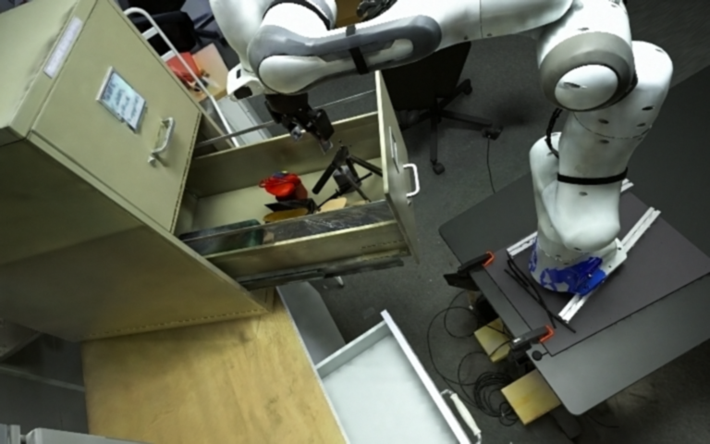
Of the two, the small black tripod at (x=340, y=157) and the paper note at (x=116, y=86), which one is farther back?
the small black tripod
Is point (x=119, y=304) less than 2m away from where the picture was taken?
yes
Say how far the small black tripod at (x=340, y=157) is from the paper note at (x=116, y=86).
0.442m
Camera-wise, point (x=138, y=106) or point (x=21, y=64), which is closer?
point (x=21, y=64)
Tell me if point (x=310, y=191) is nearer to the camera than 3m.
yes
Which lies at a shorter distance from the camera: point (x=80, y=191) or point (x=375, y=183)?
point (x=80, y=191)
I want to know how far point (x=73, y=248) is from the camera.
0.876m
